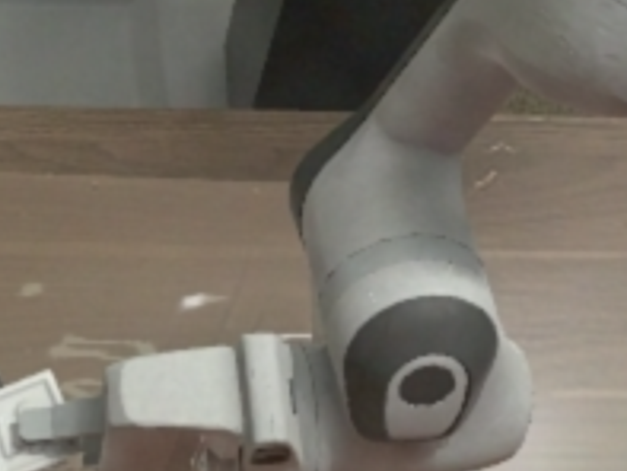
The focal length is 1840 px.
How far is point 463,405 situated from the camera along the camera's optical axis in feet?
3.319

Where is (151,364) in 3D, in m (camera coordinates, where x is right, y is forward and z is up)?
(-0.087, 0.980, -0.069)

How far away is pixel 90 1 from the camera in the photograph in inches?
76.66

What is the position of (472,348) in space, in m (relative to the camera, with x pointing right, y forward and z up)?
(0.086, 0.990, -0.061)

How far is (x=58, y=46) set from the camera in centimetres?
193.0

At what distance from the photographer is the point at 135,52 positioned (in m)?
1.940

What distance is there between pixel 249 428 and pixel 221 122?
0.415 metres

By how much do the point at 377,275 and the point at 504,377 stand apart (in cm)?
10.9

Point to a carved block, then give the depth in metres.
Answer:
[7,463], 1.027 metres

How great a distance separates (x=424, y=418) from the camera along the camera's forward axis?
39.96 inches

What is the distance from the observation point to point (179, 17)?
193.0 cm

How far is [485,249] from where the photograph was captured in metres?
1.363

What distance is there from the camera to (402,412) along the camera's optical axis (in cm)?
100.7
